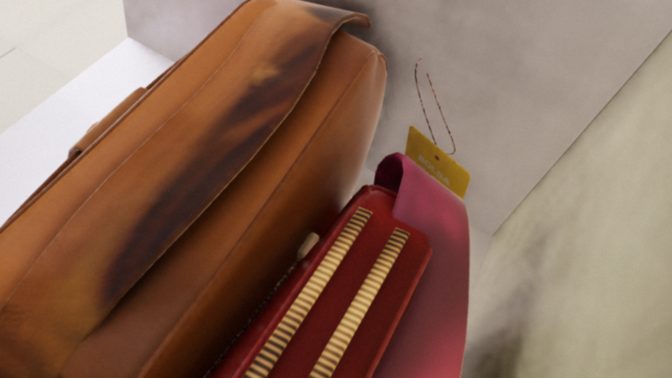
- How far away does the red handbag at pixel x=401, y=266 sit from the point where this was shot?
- 19.7 centimetres
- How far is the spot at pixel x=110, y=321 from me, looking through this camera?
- 17.3 centimetres
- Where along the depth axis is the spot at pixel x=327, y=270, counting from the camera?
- 18.6 centimetres
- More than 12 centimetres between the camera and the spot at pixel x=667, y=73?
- yes
